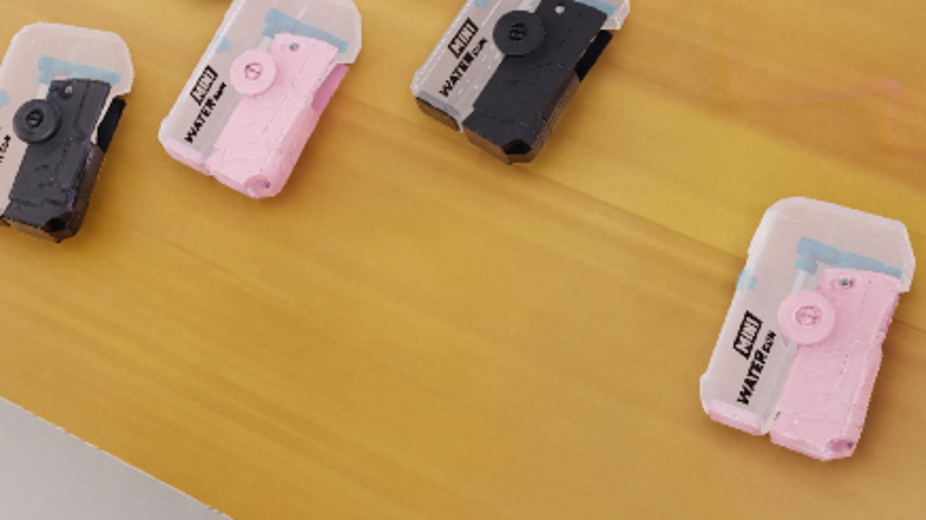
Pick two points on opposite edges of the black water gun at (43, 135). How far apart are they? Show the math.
Physical span ≈ 9.5 cm
Edges: (11, 226), (83, 27)
Span in the image = √((83 - 11)² + (226 - 27)²) = 212 px
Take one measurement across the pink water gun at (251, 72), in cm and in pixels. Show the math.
Physical span ≈ 5.7 cm
Edges: (207, 48), (321, 112)
Span in the image = √((321 - 207)² + (112 - 48)²) = 131 px
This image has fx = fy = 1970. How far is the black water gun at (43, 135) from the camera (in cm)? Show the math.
Depth = focal length · physical span / span in the image = 1970 · 9.5 / 212 = 88.3 cm
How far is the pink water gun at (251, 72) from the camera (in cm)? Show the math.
Depth = focal length · physical span / span in the image = 1970 · 5.7 / 131 = 85.7 cm
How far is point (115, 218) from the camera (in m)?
0.869
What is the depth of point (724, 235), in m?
0.790
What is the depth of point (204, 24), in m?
0.891
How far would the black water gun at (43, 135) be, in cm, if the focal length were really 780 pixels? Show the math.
Depth = focal length · physical span / span in the image = 780 · 9.5 / 212 = 35.0 cm
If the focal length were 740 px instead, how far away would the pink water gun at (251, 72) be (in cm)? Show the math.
Depth = focal length · physical span / span in the image = 740 · 5.7 / 131 = 32.2 cm
